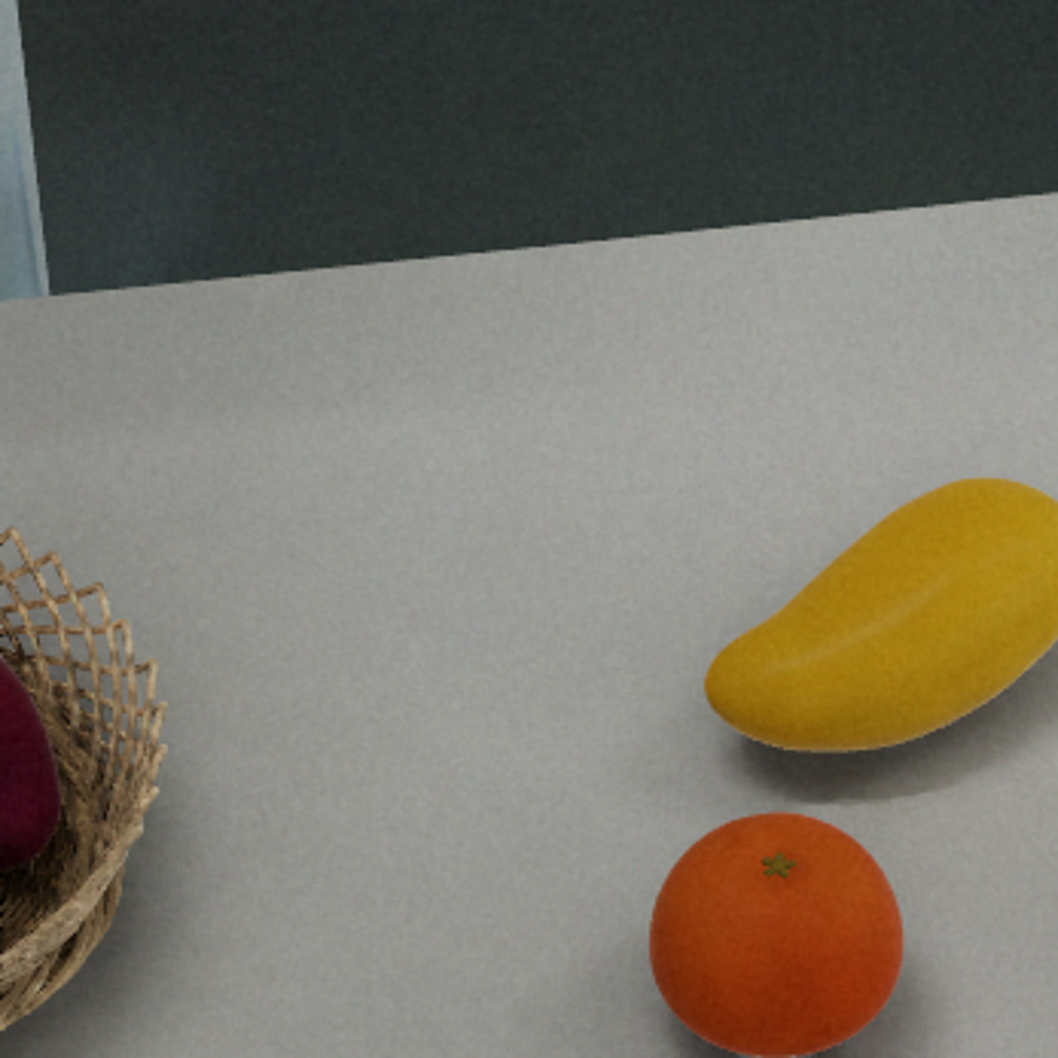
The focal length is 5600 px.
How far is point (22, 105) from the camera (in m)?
2.20
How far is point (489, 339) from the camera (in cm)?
191.6
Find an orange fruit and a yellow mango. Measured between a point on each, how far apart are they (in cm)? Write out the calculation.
Orange fruit: at (733, 934), depth ≈ 165.3 cm
Yellow mango: at (888, 669), depth ≈ 174.4 cm
Difference across the image ≈ 8.9 cm
Depth difference = 174.4 - 165.3 = 9.1 cm
Distance = sqrt(difference across the image^2 + depth difference^2) = sqrt(8.9^2 + 9.1^2) = 12.7 cm
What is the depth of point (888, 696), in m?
1.75
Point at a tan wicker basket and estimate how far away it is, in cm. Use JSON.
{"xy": [89, 830], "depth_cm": 172.2}
